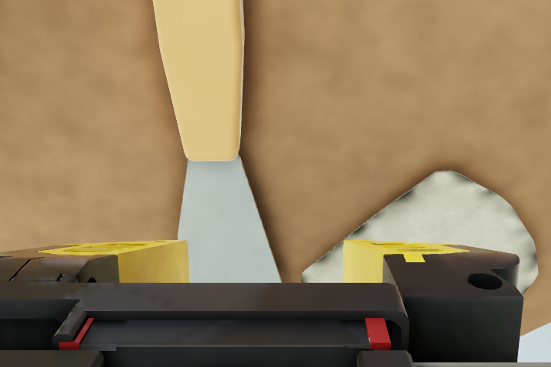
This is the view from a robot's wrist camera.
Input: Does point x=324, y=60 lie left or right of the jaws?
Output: Right, that's it.
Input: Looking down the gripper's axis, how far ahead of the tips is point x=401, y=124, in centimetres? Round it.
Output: I'd say 8 centimetres.
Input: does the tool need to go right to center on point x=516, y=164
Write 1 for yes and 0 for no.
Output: 1
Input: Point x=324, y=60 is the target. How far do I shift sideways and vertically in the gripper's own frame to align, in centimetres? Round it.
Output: Go 2 centimetres right and 5 centimetres up.
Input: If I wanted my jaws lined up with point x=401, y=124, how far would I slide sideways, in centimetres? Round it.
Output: For point x=401, y=124: 5 centimetres right.
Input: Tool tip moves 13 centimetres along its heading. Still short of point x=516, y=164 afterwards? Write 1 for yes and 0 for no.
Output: 0
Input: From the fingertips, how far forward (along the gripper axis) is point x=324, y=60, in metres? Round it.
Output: Roughly 0.06 metres.
